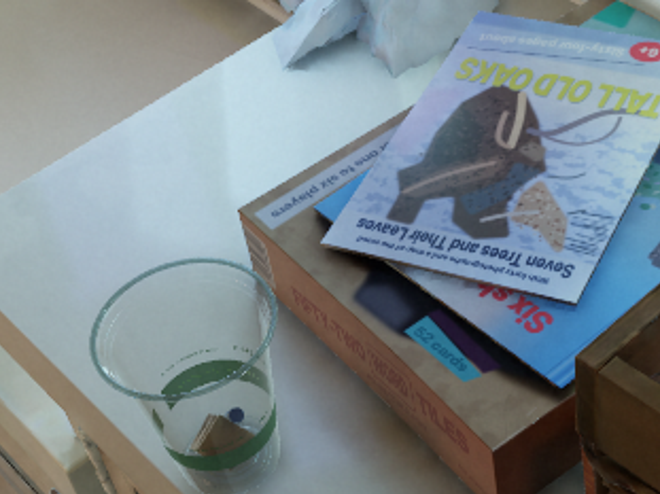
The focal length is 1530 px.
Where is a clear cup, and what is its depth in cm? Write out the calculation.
Pixel: (198, 353)
Endpoints: (182, 258), (185, 478)
Size in pixels = sqrt((185 - 182)^2 + (478 - 258)^2) = 220 px
True size ≈ 11.8 cm
Depth = focal length * true size / size in pixels = 1530 * 11.8 / 220 = 82.1 cm
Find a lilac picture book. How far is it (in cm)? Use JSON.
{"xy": [523, 185], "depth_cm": 87.2}
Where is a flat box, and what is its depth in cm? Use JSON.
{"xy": [493, 452], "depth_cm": 75.5}
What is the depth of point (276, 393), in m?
0.875
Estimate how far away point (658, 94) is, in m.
0.910
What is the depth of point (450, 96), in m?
0.936
